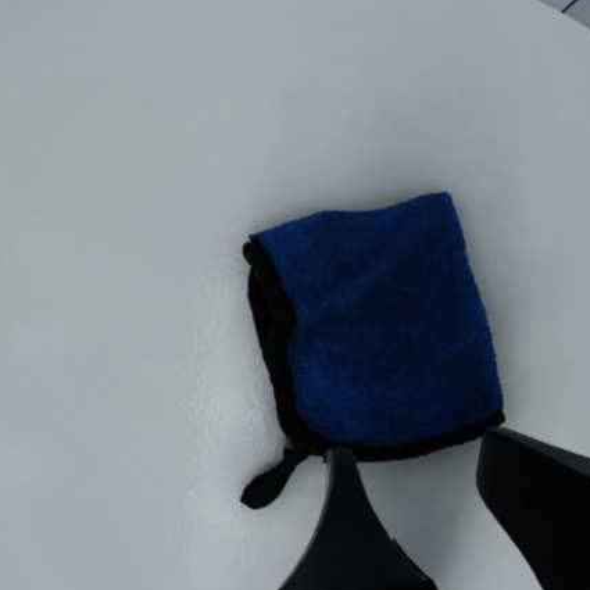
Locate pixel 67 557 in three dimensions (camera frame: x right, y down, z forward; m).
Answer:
(-0.124, 0.142, 0.172)

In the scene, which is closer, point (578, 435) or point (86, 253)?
point (86, 253)

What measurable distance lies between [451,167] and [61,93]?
0.686 feet

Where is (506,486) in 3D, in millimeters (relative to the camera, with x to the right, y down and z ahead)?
(62, 53, 101)

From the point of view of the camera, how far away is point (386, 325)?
0.585 feet

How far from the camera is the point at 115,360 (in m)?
0.181

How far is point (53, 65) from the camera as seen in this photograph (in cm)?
18.4

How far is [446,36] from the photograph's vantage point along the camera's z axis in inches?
8.11

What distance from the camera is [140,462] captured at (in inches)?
7.08

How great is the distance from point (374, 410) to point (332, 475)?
0.087 m

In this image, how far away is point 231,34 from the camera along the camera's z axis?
194mm

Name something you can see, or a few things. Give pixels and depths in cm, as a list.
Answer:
- blue rag (332, 318): 17.4 cm

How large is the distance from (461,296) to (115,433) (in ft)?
0.574

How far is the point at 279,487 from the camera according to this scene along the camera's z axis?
0.581 ft

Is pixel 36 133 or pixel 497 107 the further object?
pixel 497 107

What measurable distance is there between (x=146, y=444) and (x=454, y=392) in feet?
0.482

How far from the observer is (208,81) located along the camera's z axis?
192 millimetres
